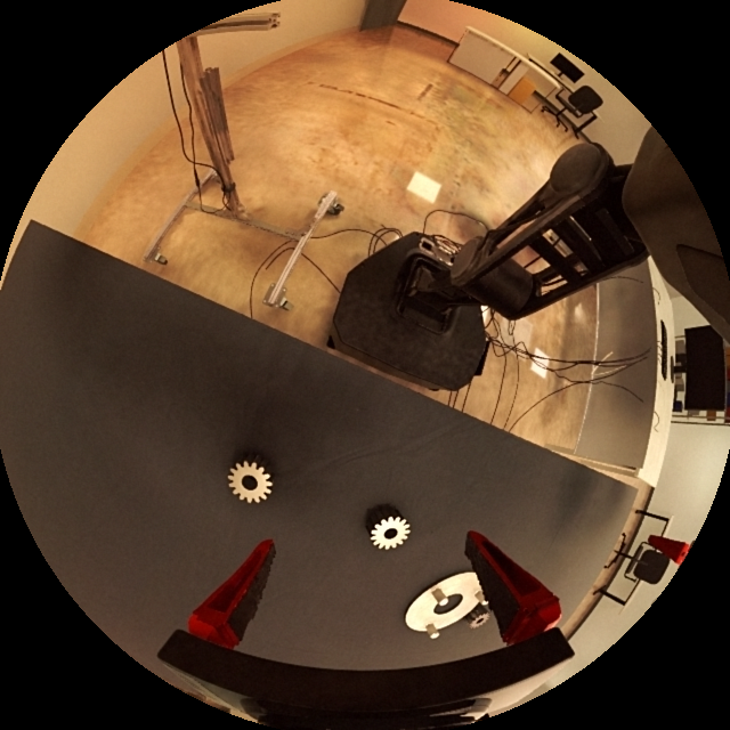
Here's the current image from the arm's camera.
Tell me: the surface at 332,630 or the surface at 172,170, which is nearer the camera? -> The surface at 332,630.
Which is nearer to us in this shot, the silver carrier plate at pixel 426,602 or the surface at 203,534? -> The surface at 203,534.
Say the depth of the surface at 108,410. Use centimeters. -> 18.7 cm.
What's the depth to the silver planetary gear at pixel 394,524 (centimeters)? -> 22.5 cm.
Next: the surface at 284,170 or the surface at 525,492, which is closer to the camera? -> The surface at 525,492.
